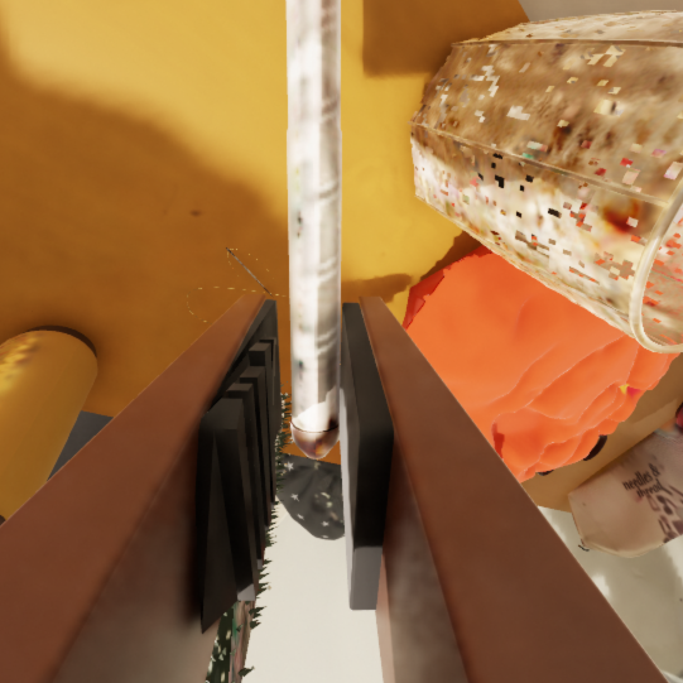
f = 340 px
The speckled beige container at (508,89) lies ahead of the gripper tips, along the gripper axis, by 7.4 cm.
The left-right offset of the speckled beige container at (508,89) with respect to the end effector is 6.7 cm to the right.
